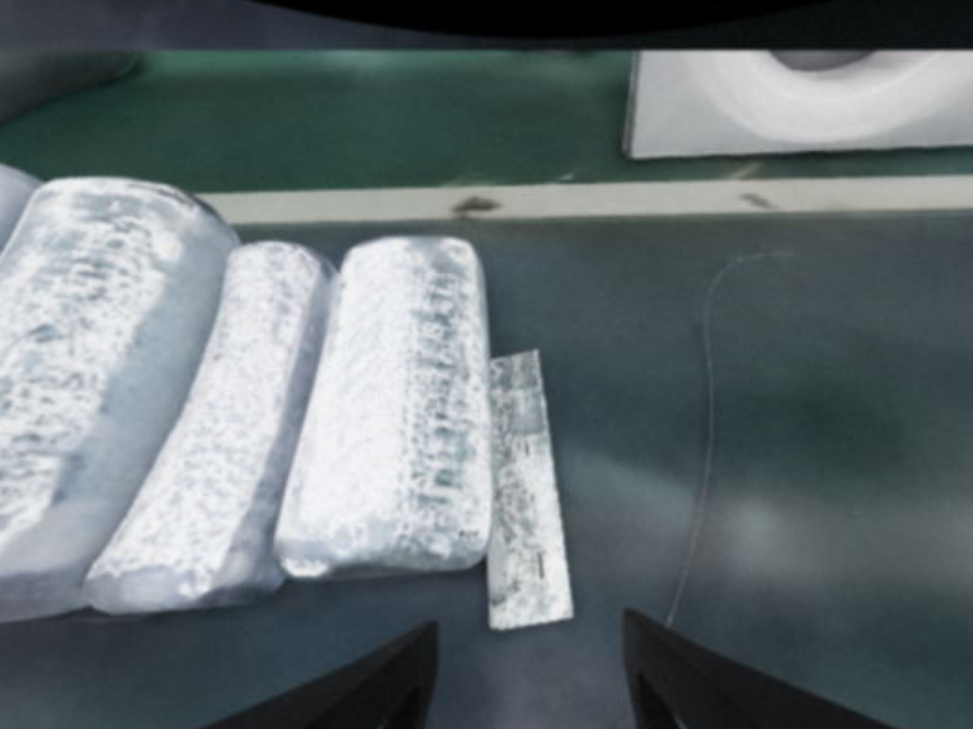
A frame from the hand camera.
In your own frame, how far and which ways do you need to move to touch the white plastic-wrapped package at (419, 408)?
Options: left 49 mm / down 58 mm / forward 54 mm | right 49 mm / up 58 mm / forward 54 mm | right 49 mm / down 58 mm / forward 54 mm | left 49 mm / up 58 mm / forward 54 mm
left 49 mm / up 58 mm / forward 54 mm

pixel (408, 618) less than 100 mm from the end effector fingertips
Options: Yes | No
Yes

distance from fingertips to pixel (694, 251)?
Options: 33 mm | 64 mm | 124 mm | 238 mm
238 mm

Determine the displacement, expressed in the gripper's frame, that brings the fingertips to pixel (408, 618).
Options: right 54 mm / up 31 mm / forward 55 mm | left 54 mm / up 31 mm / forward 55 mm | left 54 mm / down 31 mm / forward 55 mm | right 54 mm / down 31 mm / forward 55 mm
left 54 mm / down 31 mm / forward 55 mm

